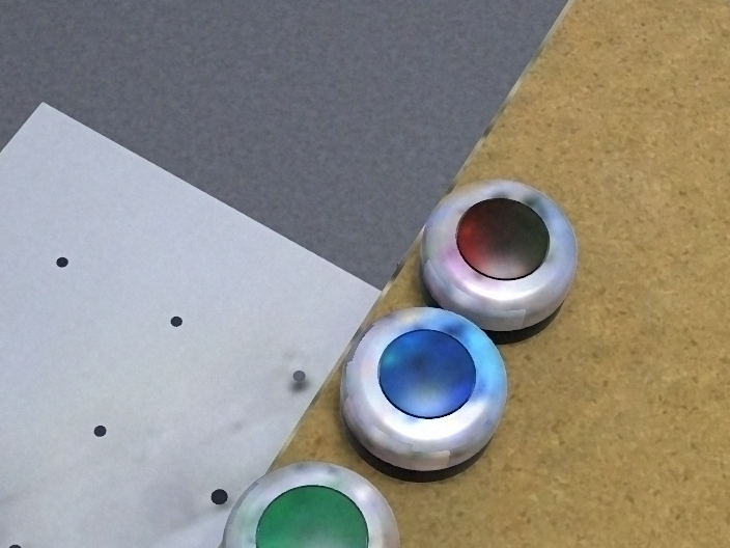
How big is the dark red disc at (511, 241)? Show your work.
True size: about 4.1 cm
Opposite edges: (458, 229), (546, 250)
Size in the image = sqrt((546 - 458)^2 + (250 - 229)^2) = 90 px
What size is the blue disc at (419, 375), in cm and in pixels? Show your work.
True size: about 4.0 cm
Opposite edges: (379, 375), (473, 375)
Size in the image = 473 - 379 = 94 px
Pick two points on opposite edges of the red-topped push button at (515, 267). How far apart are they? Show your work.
True size: about 7.1 cm
Opposite edges: (428, 218), (565, 295)
Size in the image = sqrt((565 - 428)^2 + (295 - 218)^2) = 157 px
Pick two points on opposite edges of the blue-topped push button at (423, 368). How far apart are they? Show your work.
True size: about 7.6 cm
Opposite edges: (423, 307), (423, 482)
Size in the image = 482 - 307 = 175 px
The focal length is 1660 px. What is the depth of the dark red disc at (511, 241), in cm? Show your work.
Distance = focal length * true size / size in the image = 1660 * 4.1 / 90 = 75.6 cm
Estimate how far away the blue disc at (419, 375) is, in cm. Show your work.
Distance = focal length * true size / size in the image = 1660 * 4.0 / 94 = 70.6 cm
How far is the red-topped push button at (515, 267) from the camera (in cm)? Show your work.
Distance = focal length * true size / size in the image = 1660 * 7.1 / 157 = 75.1 cm
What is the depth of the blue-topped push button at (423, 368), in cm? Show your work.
Distance = focal length * true size / size in the image = 1660 * 7.6 / 175 = 72.1 cm
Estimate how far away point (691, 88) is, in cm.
85.1
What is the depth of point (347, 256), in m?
2.170
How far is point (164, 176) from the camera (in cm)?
125.4
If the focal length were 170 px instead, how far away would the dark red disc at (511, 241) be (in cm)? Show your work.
Distance = focal length * true size / size in the image = 170 * 4.1 / 90 = 7.7 cm
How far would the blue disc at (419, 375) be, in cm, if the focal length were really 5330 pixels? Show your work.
Distance = focal length * true size / size in the image = 5330 * 4.0 / 94 = 226.8 cm
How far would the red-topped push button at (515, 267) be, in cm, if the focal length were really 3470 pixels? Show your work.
Distance = focal length * true size / size in the image = 3470 * 7.1 / 157 = 156.9 cm
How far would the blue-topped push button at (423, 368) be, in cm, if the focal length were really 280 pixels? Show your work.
Distance = focal length * true size / size in the image = 280 * 7.6 / 175 = 12.2 cm
